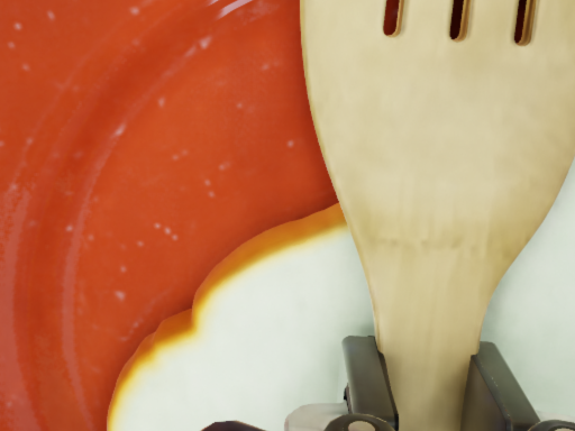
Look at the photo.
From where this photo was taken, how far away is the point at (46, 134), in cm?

Approximately 17.2cm.

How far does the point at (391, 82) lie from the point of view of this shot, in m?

The camera is 0.151m from the point at (391, 82).

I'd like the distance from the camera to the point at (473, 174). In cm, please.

The point at (473, 174) sits about 15.4cm away.

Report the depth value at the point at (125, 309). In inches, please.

Roughly 7.7in.

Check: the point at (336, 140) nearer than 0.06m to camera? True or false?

False.

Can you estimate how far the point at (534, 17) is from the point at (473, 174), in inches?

1.2in or so.

